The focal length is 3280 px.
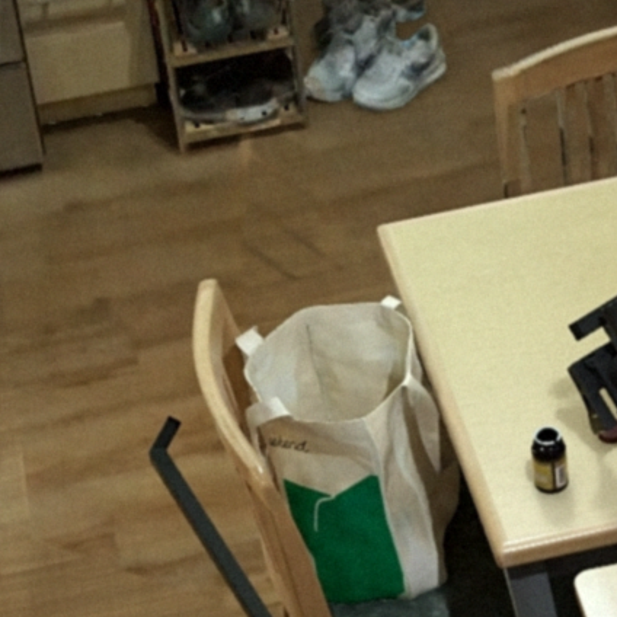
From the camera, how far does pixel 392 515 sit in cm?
462.1

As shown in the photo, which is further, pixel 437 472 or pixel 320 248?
pixel 320 248

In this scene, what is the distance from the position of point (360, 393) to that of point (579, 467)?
1.569ft

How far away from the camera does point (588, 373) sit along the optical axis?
4389 mm

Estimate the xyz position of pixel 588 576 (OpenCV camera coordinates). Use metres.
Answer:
(0.366, 0.351, 4.281)

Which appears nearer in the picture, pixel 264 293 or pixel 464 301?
pixel 464 301

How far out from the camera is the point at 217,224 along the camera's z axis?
626.0 centimetres

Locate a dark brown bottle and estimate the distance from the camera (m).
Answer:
[555, 472], 4.388 m

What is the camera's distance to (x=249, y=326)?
6005mm

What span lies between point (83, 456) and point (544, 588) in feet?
5.022

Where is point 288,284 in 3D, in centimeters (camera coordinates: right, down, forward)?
(-3.6, -4.5, 609.1)

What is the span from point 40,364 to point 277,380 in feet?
4.278

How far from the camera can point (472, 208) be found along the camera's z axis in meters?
4.935

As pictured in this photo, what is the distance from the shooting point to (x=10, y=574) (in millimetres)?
5550

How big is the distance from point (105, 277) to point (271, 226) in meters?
0.333

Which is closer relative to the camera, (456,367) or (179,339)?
(456,367)

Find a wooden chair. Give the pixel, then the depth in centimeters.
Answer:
(565, 67), 506.6 centimeters

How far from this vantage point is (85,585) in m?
5.507

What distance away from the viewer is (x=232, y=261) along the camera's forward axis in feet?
20.227
